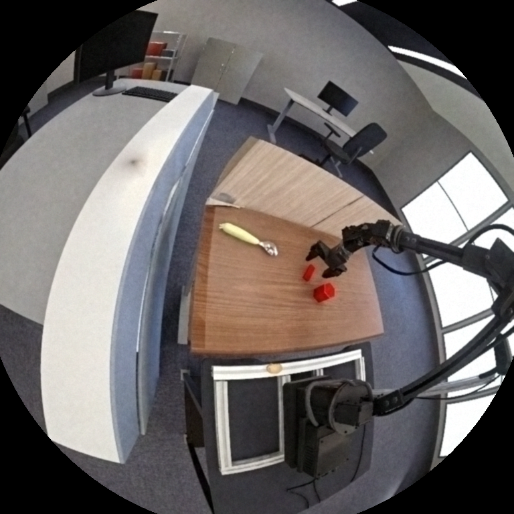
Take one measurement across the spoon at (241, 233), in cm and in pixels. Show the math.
Actual span ≈ 14.4 cm
Edges: (222, 223), (277, 251)
Apparent span = sqrt((277 - 222)^2 + (251 - 223)^2) = 62 px
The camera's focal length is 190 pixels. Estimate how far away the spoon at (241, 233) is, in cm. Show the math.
Distance = focal length * actual span / apparent span = 190 * 14.4 / 62 = 44.1 cm
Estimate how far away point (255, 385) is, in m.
0.308
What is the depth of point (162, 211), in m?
0.368
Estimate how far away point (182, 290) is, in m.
0.964
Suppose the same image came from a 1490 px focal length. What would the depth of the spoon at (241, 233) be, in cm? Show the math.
Distance = focal length * actual span / apparent span = 1490 * 14.4 / 62 = 346.1 cm
